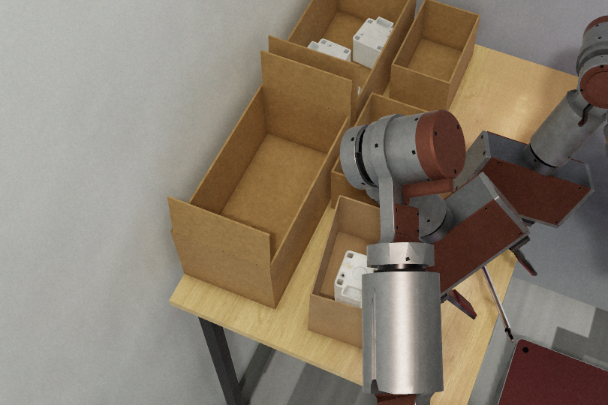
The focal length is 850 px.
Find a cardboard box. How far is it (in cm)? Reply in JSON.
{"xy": [277, 173], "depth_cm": 133.5}
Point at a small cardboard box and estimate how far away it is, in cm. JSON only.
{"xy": [422, 63], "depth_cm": 148.0}
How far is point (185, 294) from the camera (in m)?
1.214
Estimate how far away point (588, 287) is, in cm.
202.4
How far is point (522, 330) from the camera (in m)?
2.038
